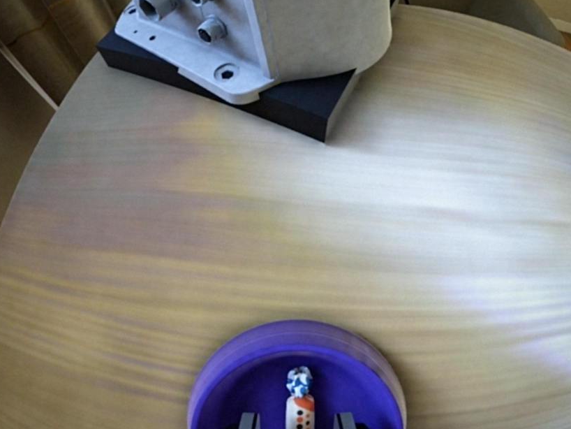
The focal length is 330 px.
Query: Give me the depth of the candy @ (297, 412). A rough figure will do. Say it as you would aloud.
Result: Fourteen centimetres
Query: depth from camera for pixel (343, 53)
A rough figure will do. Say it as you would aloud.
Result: Eighteen centimetres
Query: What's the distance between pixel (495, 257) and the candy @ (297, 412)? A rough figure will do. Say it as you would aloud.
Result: Fifteen centimetres
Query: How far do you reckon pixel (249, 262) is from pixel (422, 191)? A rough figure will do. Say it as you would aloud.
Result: Twelve centimetres
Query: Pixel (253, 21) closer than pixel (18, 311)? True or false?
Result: True
